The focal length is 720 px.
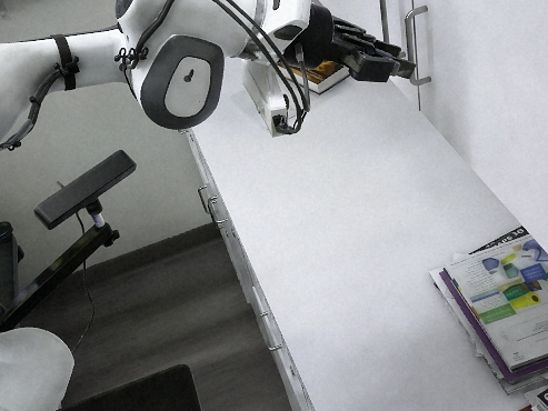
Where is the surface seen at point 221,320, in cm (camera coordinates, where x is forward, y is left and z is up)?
(258.5, 18.6, -41.2)

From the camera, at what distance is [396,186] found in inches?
64.70

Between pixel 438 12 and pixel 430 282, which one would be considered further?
pixel 430 282

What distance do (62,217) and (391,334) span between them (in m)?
0.625

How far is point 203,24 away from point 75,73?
0.628 feet

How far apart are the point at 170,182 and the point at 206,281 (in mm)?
398

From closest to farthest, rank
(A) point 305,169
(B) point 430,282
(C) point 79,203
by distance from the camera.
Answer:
(C) point 79,203
(B) point 430,282
(A) point 305,169

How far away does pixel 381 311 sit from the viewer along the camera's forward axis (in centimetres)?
138.3

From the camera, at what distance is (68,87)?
87.5 centimetres

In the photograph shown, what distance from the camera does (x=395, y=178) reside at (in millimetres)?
1664

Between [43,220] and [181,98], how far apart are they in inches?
16.45

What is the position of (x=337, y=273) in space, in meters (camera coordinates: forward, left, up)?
(1.479, -0.131, -0.141)

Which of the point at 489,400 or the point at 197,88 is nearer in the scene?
the point at 197,88

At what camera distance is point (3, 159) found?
2.410m

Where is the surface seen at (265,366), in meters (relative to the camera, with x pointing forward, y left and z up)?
(2.399, 0.029, -0.537)

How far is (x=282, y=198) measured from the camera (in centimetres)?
168.9

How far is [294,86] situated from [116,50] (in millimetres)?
1189

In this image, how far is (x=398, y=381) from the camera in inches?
49.57

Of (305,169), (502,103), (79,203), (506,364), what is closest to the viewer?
(502,103)

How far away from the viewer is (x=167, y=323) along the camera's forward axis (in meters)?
2.626

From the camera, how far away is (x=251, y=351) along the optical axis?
8.054 feet

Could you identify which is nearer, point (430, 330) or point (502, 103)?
point (502, 103)

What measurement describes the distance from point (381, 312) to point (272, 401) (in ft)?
3.355
